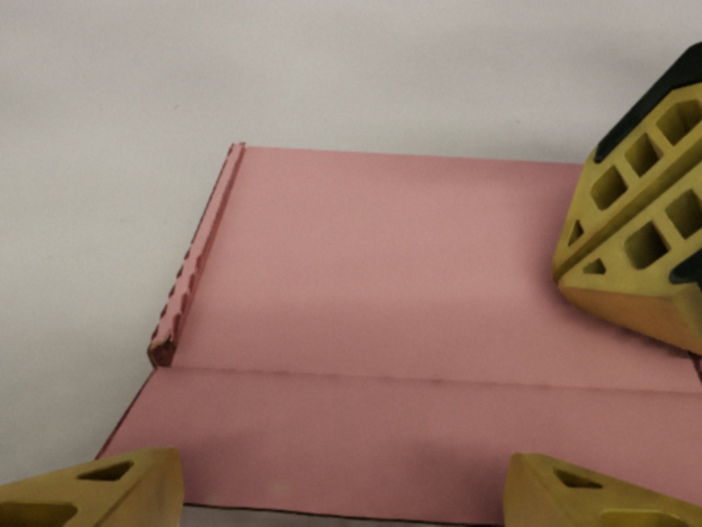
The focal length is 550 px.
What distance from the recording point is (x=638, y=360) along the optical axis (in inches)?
5.72

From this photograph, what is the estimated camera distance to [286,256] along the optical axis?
173 millimetres

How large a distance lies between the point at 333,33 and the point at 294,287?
0.912 ft

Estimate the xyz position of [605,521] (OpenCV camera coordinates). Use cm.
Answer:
(3.3, 3.4, 7.1)

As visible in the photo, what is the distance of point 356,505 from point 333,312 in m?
0.057

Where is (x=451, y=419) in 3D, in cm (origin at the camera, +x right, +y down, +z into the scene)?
(2.4, 3.8, 13.1)

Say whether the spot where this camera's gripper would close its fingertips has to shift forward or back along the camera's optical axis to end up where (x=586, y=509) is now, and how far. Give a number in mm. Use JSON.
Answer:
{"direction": "back", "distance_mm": 25}

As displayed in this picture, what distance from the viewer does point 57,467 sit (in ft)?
0.553

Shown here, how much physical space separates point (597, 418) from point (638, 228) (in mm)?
47

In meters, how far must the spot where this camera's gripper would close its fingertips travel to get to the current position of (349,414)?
0.037

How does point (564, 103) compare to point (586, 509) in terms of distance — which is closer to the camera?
point (586, 509)

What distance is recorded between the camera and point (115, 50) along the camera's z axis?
1.192 feet

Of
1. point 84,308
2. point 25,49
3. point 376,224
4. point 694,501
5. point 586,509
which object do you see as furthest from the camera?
point 25,49

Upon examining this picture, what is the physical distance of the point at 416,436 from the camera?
0.417 ft

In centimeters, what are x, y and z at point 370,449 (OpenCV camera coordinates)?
(0.4, 4.2, 12.4)

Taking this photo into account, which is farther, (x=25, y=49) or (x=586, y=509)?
(x=25, y=49)

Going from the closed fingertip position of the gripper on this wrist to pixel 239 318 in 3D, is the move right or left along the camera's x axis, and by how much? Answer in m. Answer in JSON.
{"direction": "left", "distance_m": 0.031}

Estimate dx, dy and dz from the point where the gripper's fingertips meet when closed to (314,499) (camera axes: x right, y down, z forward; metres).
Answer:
(-0.007, 0.013, 0.018)

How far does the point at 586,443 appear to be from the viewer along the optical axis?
126 mm

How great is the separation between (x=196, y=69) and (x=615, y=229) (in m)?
0.286

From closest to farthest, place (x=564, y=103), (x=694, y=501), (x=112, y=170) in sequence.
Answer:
1. (x=694, y=501)
2. (x=112, y=170)
3. (x=564, y=103)

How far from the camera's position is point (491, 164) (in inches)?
8.19

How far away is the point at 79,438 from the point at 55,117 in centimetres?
20.2

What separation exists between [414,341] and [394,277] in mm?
24

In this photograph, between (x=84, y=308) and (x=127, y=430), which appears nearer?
(x=127, y=430)

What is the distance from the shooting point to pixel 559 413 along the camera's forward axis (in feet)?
0.437

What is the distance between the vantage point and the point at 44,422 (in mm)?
179
